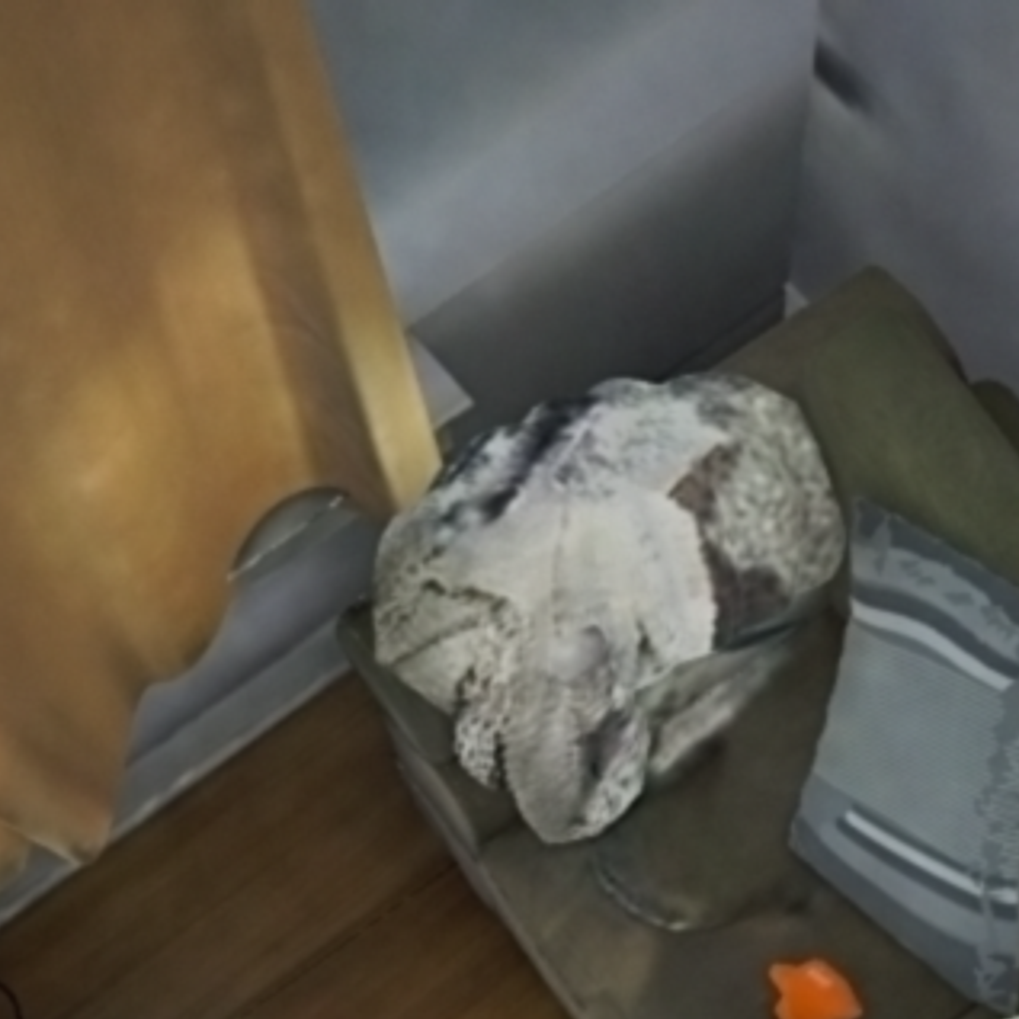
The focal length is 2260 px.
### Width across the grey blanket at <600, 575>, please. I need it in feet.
Somewhere near 1.3 ft.

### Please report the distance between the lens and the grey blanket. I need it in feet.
About 8.8 ft.

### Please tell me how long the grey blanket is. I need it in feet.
Around 1.8 ft long.

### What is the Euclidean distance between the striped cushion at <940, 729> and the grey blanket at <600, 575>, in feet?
Just about 1.5 ft.

